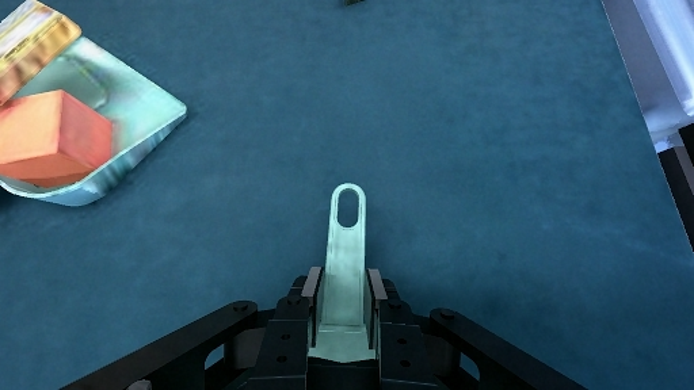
Say whether the surface at [133, 165] is located less than 50cm from the camera that shot this. yep
Which is nearer to us in this shot, the surface at [630, 99] or the surface at [530, 267]? Answer in a sentence. In this photo, of the surface at [630, 99] and the surface at [530, 267], the one closer to the camera is the surface at [530, 267].
Distance, the surface at [630, 99] to the surface at [691, 337] (cm)? Answer in a sentence. The actual distance between the surface at [630, 99] and the surface at [691, 337] is close to 19.1cm.
Camera-to-surface at [681, 253] range (cm)? Answer in a sentence. The range from the camera to the surface at [681, 253] is 22.0cm.
From the camera, how far is the surface at [640, 343] (cm)? Answer in a sentence. The scene depth at the surface at [640, 343] is 20.4cm.
What depth does the camera see the surface at [691, 337] at (cm)? Answer in a sentence. From the lens, the surface at [691, 337] is about 20.5cm away.
I want to know how far the surface at [605, 283] is from the camera. In cm, please. Answer in a sentence. The depth of the surface at [605, 283] is 21.4cm.
Now find how far the surface at [640, 343] is from the surface at [681, 253]. In cm, please. Answer in a sentence. The distance separating the surface at [681, 253] and the surface at [640, 343] is roughly 7.7cm.
